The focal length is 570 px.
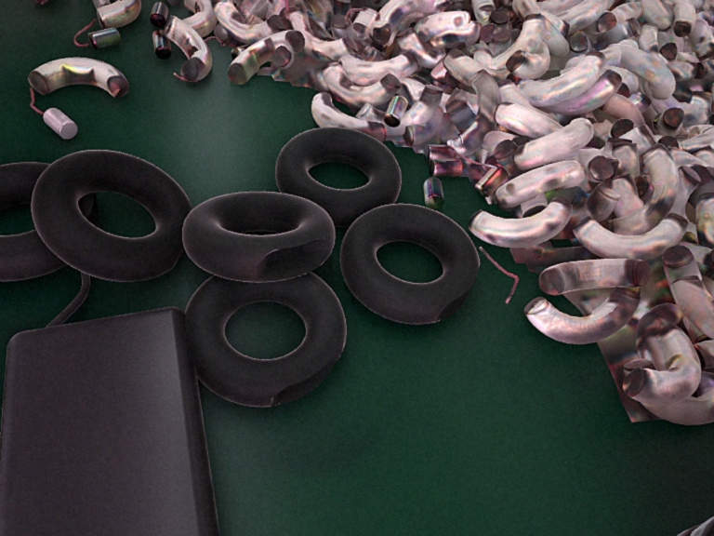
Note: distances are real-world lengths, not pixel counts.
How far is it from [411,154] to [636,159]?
131 mm

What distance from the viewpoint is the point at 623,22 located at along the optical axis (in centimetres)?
40.0

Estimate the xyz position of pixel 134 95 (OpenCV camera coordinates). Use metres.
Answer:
(-0.144, -0.111, 0.366)

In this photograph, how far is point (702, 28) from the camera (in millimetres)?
446

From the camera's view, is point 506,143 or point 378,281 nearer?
point 378,281

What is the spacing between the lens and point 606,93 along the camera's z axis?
1.136 ft

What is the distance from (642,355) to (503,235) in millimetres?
91

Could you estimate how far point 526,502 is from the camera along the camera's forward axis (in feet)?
0.767

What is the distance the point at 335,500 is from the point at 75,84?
0.306m

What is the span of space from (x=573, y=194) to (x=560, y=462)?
0.160 m

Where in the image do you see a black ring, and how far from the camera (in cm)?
(80,177), 26.2 cm

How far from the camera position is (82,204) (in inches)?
10.68

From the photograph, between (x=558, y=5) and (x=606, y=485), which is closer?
(x=606, y=485)

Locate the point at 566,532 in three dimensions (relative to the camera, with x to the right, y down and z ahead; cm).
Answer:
(8.4, 10.6, 22.8)

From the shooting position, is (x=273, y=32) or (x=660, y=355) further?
(x=273, y=32)

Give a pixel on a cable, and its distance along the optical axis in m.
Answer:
(73, 305), 0.251 m

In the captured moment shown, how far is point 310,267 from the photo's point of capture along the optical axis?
26.4cm

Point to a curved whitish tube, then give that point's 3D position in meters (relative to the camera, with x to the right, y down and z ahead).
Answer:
(61, 71), at (-0.182, -0.121, 0.350)

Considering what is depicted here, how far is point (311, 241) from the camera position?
0.267m

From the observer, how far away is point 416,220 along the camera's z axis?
0.993 ft
